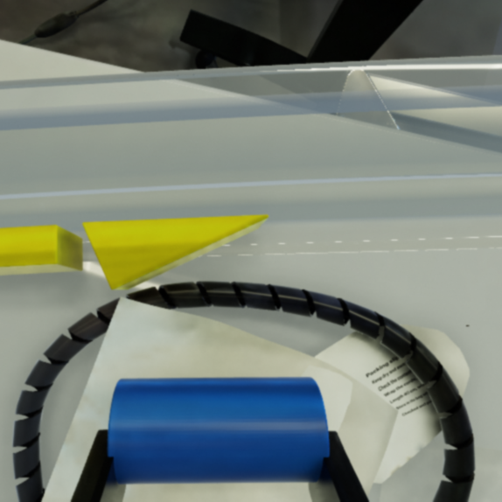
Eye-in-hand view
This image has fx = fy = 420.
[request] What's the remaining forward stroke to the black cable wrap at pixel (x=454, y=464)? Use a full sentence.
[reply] In the gripper's forward direction, the gap from the tips to the black cable wrap at pixel (x=454, y=464) measures 1.0 inches.
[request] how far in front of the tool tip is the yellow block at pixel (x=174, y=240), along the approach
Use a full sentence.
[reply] For the fingertips to be even with the yellow block at pixel (x=174, y=240), the arm must advance 1.1 inches.
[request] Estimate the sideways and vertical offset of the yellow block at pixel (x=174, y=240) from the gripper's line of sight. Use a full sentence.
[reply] Centering the claw on the yellow block at pixel (x=174, y=240) means moving it 0.6 inches left and 2.4 inches up.
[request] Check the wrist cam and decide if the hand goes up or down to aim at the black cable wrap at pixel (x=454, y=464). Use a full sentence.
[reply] To line up on the black cable wrap at pixel (x=454, y=464), the camera view shows the gripper should go down.
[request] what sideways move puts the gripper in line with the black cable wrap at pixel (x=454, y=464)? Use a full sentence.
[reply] With respect to the gripper tips, the lateral displacement of the black cable wrap at pixel (x=454, y=464) is 3.7 inches right.
